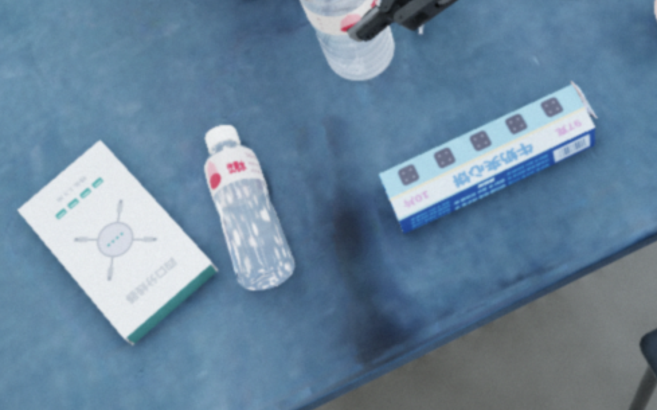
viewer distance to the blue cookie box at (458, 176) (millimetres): 1119
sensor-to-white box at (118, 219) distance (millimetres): 1194
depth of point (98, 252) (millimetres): 1185
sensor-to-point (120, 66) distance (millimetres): 1294
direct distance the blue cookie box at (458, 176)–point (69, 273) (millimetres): 409
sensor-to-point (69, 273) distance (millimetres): 1210
